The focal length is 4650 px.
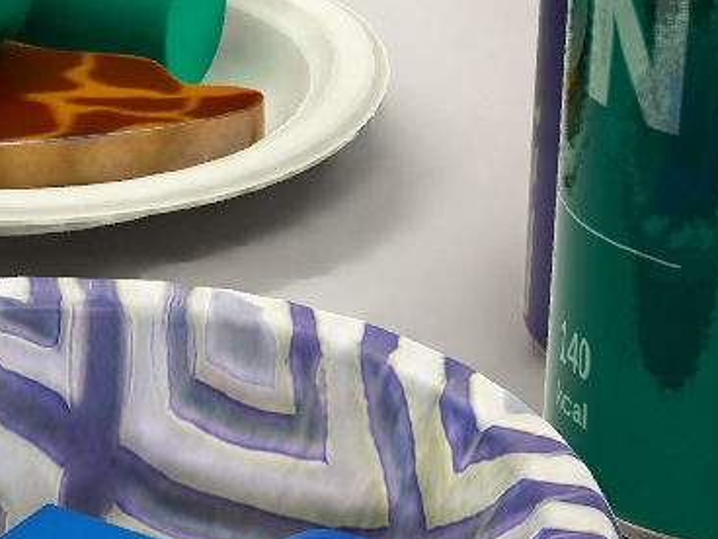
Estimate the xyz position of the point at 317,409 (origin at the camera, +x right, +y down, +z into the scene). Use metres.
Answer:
(-0.006, 0.021, 0.688)

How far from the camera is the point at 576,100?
2.300ft

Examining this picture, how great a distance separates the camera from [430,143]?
87.4cm

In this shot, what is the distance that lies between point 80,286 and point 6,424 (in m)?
0.024

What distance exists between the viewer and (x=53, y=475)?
2.285 ft

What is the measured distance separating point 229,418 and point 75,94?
0.544 feet

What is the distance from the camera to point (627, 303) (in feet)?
2.294

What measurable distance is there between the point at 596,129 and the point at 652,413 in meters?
0.044

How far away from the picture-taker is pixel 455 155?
2.851 ft

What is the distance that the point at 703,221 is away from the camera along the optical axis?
0.686 metres

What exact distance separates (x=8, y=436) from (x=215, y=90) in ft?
0.549

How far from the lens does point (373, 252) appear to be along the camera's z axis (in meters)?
0.825

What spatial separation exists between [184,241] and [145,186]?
2.4 centimetres

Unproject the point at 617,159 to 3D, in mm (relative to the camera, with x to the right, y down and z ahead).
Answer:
(38, -16, 693)

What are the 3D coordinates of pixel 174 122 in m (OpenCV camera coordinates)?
(-0.033, -0.026, 0.835)

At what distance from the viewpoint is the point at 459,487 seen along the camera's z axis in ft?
2.193

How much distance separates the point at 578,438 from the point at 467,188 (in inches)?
5.71

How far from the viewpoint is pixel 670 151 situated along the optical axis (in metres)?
0.685
